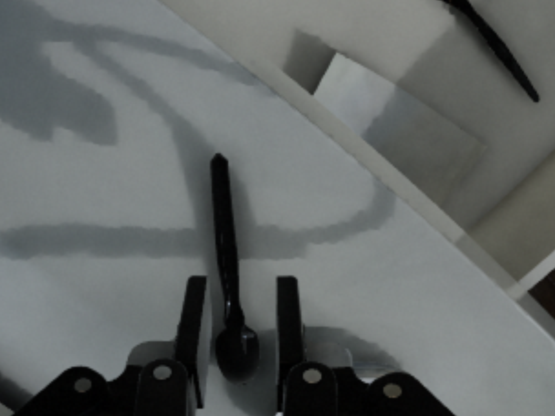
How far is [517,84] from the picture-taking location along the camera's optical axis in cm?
30.8

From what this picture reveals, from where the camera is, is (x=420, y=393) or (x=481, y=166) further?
(x=481, y=166)

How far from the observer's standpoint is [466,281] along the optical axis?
0.689 feet

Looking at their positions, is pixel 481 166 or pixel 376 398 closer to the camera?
pixel 376 398

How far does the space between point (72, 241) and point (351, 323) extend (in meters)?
0.141

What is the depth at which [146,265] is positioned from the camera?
219mm

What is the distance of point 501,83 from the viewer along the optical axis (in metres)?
0.308

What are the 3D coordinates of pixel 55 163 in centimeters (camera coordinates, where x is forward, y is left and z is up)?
(19.7, 9.8, 1.9)

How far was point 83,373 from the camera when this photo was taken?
0.346 feet

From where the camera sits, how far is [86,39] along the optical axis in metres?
0.169

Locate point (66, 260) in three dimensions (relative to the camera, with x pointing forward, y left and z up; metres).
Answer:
(0.223, 0.105, -0.027)

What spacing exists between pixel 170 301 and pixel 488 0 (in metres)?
0.274

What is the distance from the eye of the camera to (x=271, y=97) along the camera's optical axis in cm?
17.6

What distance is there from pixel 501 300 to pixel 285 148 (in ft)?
0.424

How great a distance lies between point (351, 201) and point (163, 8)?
0.347 feet

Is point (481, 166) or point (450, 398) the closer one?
point (450, 398)

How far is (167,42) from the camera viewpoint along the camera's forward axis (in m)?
0.168

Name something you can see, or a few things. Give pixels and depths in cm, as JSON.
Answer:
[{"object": "black spoon", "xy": [232, 343], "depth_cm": 22.4}]
